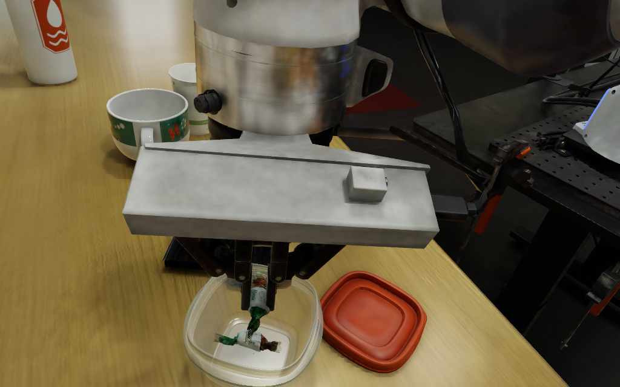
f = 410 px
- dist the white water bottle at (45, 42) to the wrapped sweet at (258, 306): 30 inches
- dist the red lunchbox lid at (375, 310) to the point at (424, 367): 3 inches
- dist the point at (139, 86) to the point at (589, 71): 47 inches
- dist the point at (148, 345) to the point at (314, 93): 13 inches
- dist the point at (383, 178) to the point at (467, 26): 3 inches
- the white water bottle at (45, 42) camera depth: 31 inches
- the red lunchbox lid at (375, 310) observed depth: 18 inches
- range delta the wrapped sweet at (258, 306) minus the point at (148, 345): -3 inches
